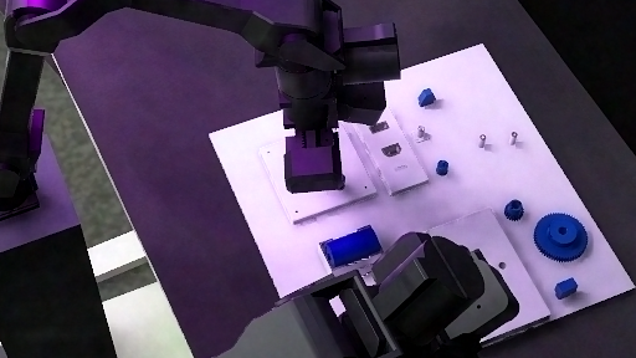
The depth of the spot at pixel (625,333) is 1.39 m.
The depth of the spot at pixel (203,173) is 1.48 m.
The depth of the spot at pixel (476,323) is 0.96 m.
